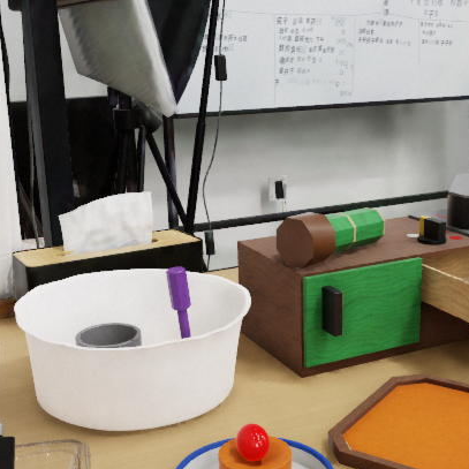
What's the cap near (293, 243)'s width? (Unit: centimeters) Return JSON. Answer: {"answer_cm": 6.0}
At what distance from the camera does the octagonal tray near (439, 453) appear? (Unit: centimeters) Return JSON. Answer: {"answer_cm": 65.5}
What is the true 3D distance from the cap near (293, 243) to the octagonal tray near (439, 453)? (Unit: centimeters) Return JSON. Answer: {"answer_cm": 25.7}
